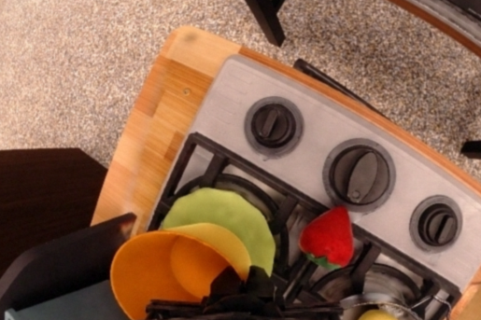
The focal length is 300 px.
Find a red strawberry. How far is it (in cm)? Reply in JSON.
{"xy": [331, 249], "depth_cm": 19.0}
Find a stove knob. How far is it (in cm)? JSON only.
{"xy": [442, 228], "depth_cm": 19.6}
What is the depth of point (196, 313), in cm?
13.5
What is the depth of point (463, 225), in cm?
21.1
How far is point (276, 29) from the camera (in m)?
0.64
